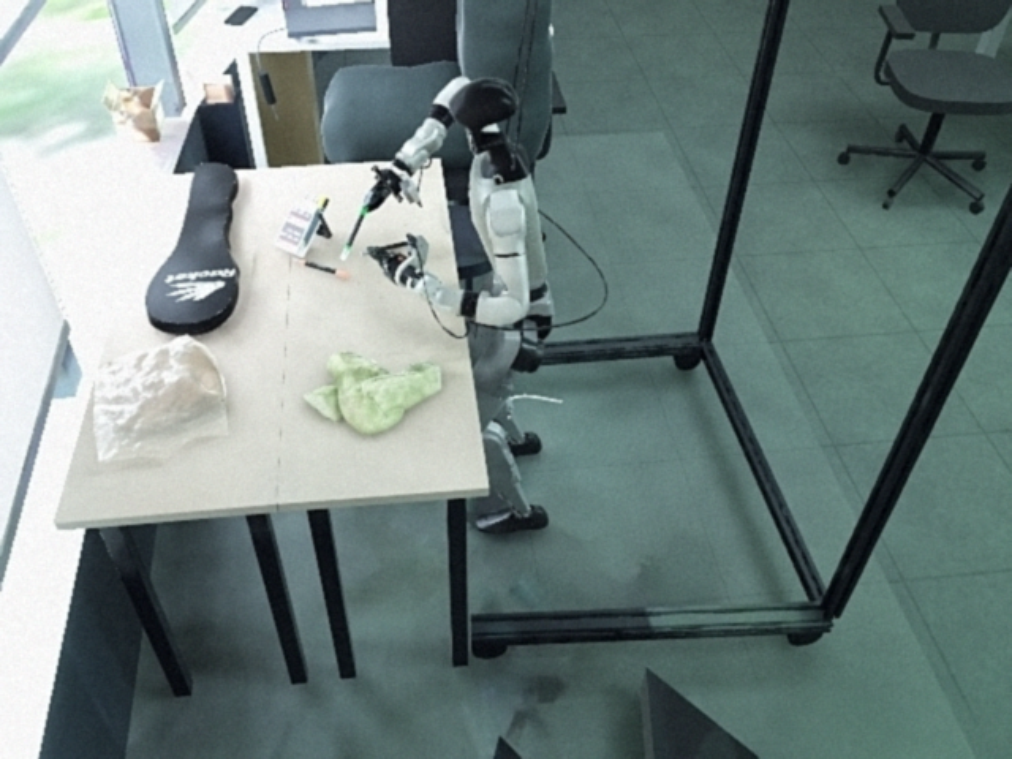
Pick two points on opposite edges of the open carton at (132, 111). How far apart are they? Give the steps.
Physical size ≈ 18.8 cm
Endpoints: (109, 111), (162, 111)
Size in the image = 162 − 109 = 53 px
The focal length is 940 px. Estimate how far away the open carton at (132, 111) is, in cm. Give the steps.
Depth = focal length × physical size / size in the image = 940 × 18.8 / 53 = 333.4 cm
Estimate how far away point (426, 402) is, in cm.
194.9
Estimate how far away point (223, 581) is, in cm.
254.0
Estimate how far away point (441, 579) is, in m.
2.558
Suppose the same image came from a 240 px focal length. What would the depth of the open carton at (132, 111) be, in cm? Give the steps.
Depth = focal length × physical size / size in the image = 240 × 18.8 / 53 = 85.1 cm
